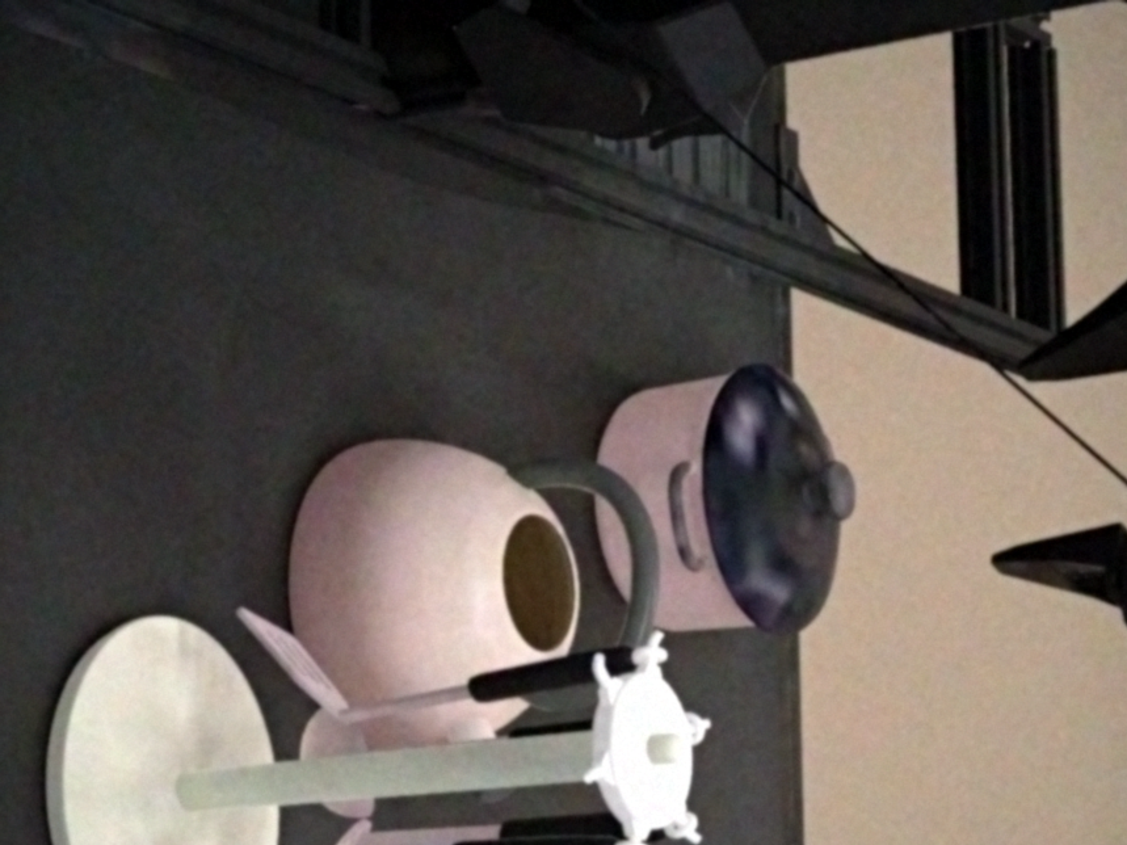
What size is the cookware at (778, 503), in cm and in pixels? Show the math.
Physical size ≈ 11.2 cm
Endpoints: (778, 369), (778, 634)
Size in pixels = 634 − 369 = 265 px
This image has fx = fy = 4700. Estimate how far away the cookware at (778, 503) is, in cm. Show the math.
Distance = focal length × physical size ÷ size in pixels = 4700 × 11.2 ÷ 265 = 198.6 cm
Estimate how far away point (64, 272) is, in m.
1.65
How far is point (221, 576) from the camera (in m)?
1.71
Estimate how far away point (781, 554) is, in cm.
193.3
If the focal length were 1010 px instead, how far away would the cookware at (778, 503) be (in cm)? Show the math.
Distance = focal length × physical size ÷ size in pixels = 1010 × 11.2 ÷ 265 = 42.7 cm
